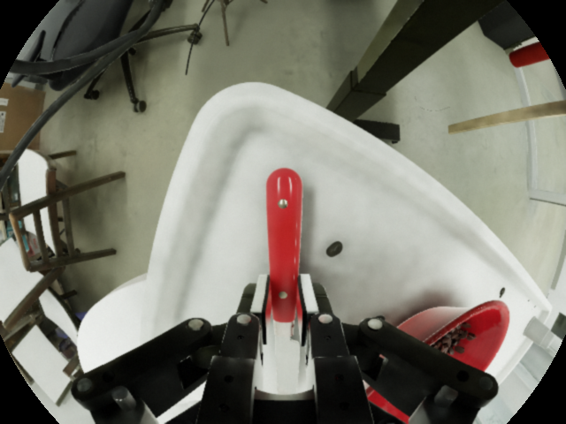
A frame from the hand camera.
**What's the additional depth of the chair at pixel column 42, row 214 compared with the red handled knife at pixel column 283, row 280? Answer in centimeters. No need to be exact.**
41 centimetres.

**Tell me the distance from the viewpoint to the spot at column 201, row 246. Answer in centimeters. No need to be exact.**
13 centimetres.

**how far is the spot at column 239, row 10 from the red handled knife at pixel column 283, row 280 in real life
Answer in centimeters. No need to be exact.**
121 centimetres.

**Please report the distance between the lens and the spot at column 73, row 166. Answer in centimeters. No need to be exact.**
83 centimetres.

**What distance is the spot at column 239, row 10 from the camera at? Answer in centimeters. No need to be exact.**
69 centimetres.

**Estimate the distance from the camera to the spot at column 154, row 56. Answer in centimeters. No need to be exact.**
73 centimetres.

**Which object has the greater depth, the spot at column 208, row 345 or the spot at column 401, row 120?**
The spot at column 401, row 120.

